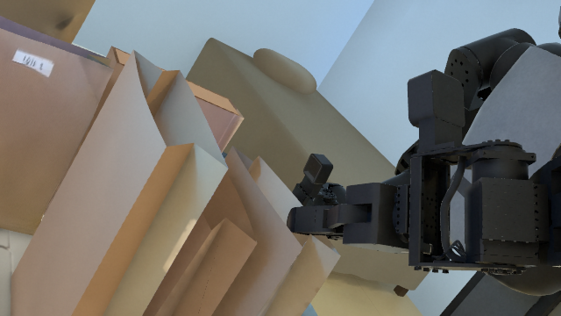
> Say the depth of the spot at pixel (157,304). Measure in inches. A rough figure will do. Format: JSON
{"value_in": 21}
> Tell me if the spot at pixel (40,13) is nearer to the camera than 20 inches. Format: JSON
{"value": false}
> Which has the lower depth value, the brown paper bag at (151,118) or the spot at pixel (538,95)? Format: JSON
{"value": "brown paper bag at (151,118)"}
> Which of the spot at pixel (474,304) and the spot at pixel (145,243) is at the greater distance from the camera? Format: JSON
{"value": "spot at pixel (474,304)"}
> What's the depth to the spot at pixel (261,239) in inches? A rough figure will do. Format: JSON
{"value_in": 22}
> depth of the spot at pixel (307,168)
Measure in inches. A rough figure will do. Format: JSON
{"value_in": 41}
